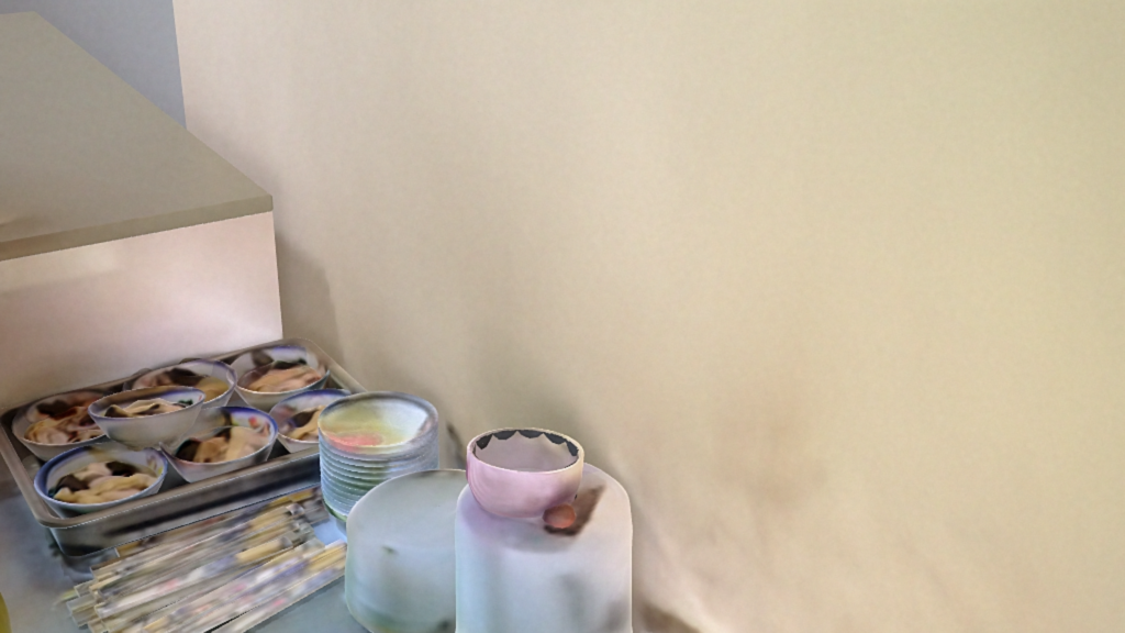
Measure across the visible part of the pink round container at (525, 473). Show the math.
True size ≈ 9.3 cm
Edge pixels: (465, 464), (579, 482)
Size in pixels = sqrt((579 - 465)^2 + (482 - 464)^2) = 115 px
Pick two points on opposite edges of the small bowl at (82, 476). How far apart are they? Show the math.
True size ≈ 13.2 cm
Edge pixels: (38, 493), (164, 456)
Size in pixels = sqrt((164 - 38)^2 + (493 - 456)^2) = 131 px
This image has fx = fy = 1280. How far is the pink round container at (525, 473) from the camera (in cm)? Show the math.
Distance from the camera = focal length * true size / size in pixels = 1280 * 9.3 / 115 = 103.5 cm
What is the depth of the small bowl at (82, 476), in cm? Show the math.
Distance from the camera = focal length * true size / size in pixels = 1280 * 13.2 / 131 = 129.0 cm
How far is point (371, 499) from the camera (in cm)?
123.8
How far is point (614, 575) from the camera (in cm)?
104.6
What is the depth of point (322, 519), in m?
1.363
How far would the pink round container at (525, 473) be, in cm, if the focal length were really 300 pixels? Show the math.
Distance from the camera = focal length * true size / size in pixels = 300 * 9.3 / 115 = 24.3 cm
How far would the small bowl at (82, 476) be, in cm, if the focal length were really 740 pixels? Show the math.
Distance from the camera = focal length * true size / size in pixels = 740 * 13.2 / 131 = 74.6 cm
